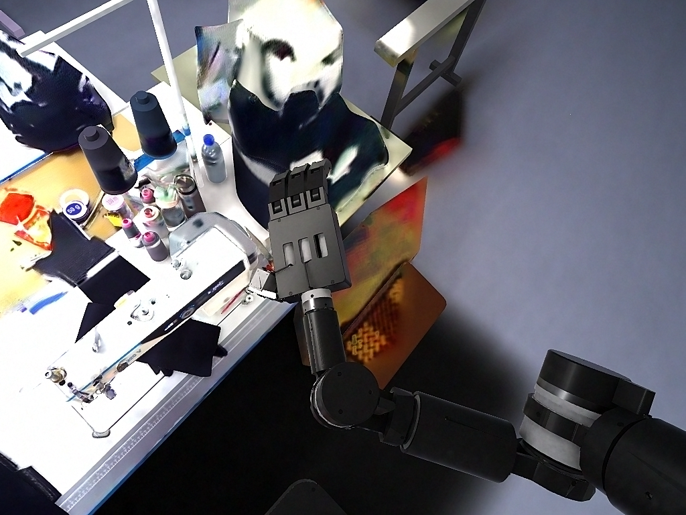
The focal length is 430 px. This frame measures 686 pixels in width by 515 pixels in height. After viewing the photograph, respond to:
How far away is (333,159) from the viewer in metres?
1.481

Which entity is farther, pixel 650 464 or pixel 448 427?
pixel 448 427

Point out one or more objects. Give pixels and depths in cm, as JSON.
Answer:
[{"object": "clear bottle", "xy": [213, 162], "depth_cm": 131.9}, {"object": "white sewing machine", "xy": [216, 259], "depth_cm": 108.5}, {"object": "brown-orange woven-patterned box", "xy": [372, 335], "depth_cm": 151.5}, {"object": "thread cone", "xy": [154, 135], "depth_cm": 104.4}, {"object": "black fabric scrap", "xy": [75, 257], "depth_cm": 126.3}]

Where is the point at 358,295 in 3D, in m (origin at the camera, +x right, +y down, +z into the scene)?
(0.057, 0.143, 1.627)

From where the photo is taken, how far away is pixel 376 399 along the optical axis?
487mm

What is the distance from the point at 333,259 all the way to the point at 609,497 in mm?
428

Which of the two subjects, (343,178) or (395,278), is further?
(395,278)

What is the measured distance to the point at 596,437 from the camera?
0.469 metres

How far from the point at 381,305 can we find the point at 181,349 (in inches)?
27.53

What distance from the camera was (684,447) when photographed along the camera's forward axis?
0.409 m

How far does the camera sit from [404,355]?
150.2 centimetres

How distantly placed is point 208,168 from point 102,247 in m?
0.391

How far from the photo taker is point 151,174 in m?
1.218

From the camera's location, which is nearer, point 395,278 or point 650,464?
point 650,464

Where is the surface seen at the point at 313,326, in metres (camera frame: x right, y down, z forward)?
(-0.041, 0.097, 0.610)

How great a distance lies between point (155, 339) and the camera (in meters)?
1.042

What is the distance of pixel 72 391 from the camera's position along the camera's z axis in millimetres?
912

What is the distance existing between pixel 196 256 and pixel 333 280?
0.574 meters
